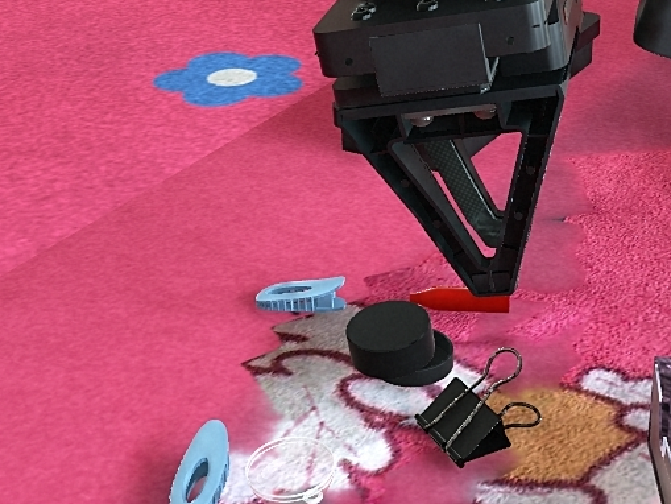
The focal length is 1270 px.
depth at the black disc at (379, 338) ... 45.8 centimetres
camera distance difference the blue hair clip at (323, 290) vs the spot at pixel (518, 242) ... 11.1 centimetres
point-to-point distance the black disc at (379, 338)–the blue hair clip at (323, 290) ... 5.6 centimetres
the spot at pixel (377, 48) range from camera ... 34.5 centimetres
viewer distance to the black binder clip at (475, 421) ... 42.7 centimetres
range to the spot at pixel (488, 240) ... 43.8 centimetres
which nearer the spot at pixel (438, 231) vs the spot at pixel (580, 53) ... the spot at pixel (438, 231)
